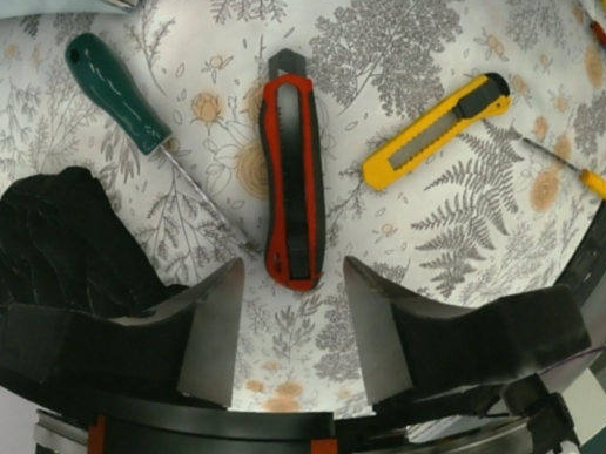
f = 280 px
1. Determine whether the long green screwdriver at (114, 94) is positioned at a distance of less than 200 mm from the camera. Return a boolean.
True
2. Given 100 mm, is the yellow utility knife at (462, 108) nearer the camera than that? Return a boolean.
False
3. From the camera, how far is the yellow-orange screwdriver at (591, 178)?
164 mm
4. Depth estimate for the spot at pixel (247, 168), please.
175 mm
